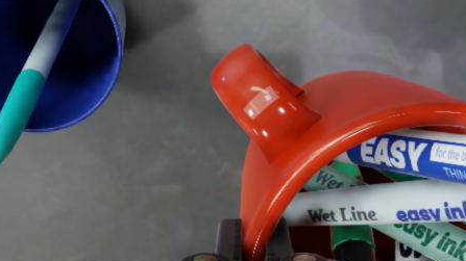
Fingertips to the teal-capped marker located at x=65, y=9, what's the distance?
7.9 inches
